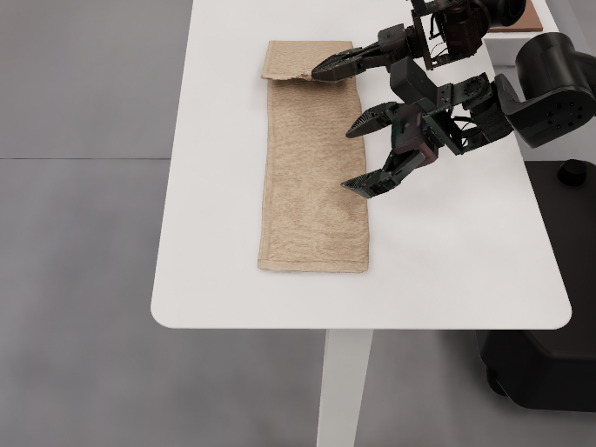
The spot at x=53, y=301 lies at roughly one hundred ninety-nine centimetres from the camera.
Seen from the camera, the spot at x=379, y=163 lies at a depth of one hundred twenty-three centimetres.
Relative to the camera, the spot at x=150, y=388 is deeper than the spot at x=590, y=348 by twenty-six centimetres.
For the spot at x=334, y=105 versus the spot at x=304, y=400, the deeper object is the spot at x=304, y=400.
